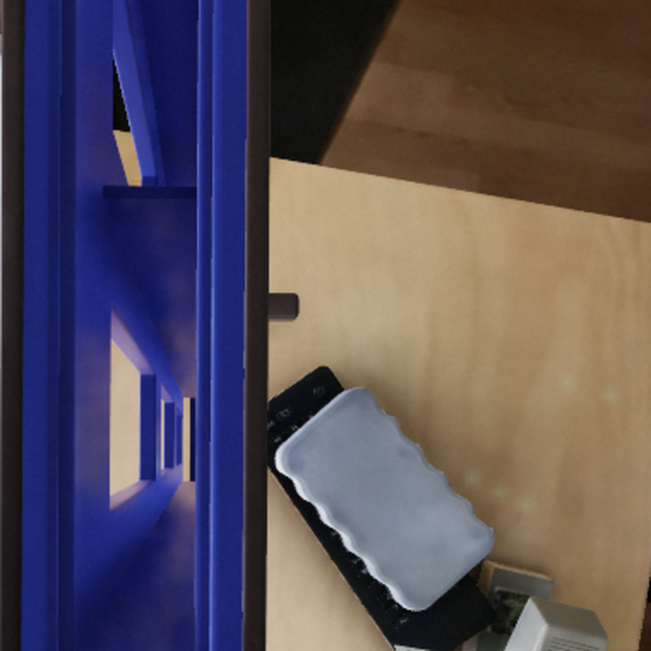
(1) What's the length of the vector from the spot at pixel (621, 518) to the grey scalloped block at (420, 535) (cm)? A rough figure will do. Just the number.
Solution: 14
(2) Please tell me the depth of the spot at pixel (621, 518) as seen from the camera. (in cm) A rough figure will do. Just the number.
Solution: 36
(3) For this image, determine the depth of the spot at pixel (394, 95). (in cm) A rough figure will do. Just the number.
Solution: 123
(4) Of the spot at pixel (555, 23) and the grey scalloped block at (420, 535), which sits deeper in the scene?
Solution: spot at pixel (555, 23)
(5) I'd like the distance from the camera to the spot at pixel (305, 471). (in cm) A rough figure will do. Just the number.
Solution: 27
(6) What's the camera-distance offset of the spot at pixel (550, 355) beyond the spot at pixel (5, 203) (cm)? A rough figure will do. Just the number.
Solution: 33
